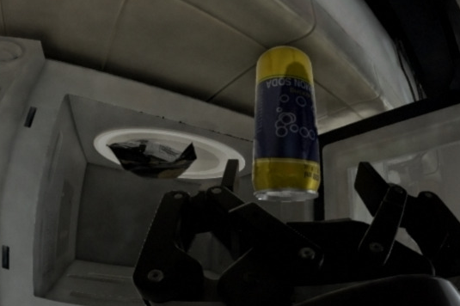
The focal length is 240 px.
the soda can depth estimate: 187 millimeters
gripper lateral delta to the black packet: left: 163 millimeters
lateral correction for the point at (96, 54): left
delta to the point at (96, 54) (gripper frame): left: 220 millimeters; up: 97 millimeters; forward: 94 millimeters
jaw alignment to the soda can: left: 2 millimeters; up: 21 millimeters
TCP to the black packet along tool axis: 96 millimeters
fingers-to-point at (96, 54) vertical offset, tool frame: up: 97 millimeters
